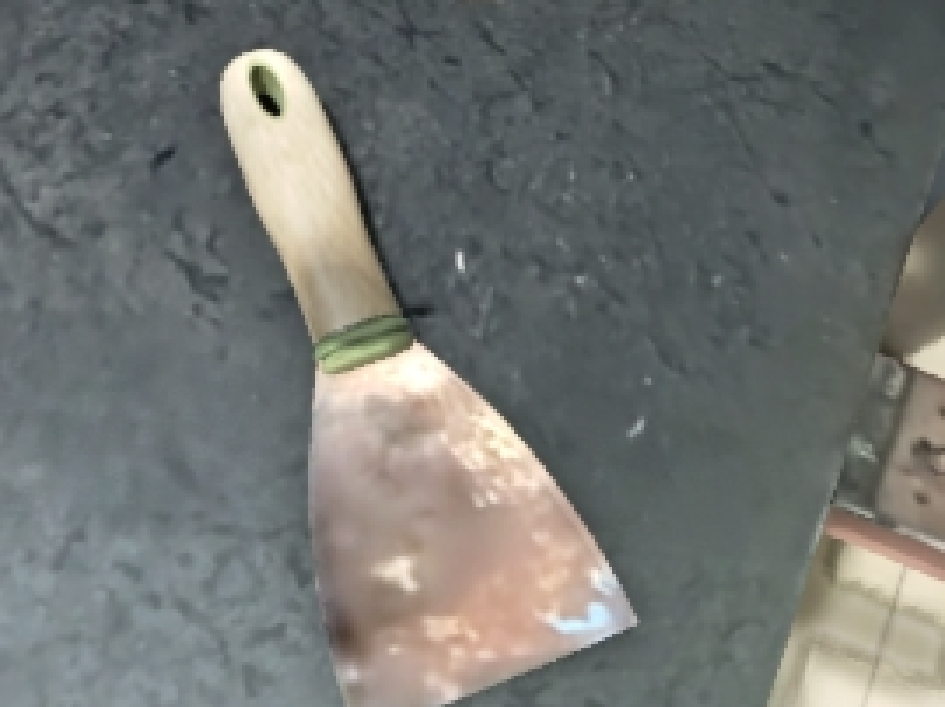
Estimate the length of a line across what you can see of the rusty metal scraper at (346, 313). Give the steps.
Physical size ≈ 18.9 cm
Edges: (240, 56), (498, 682)
Apparent size = sqrt((498 - 240)^2 + (682 - 56)^2) = 677 px
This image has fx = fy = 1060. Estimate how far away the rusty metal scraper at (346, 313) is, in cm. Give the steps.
Depth = focal length * physical size / apparent size = 1060 * 18.9 / 677 = 29.6 cm
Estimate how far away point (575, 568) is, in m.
0.27
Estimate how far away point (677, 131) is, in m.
0.32
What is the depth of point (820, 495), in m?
0.28
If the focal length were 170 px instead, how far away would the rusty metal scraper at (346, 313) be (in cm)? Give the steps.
Depth = focal length * physical size / apparent size = 170 * 18.9 / 677 = 4.7 cm
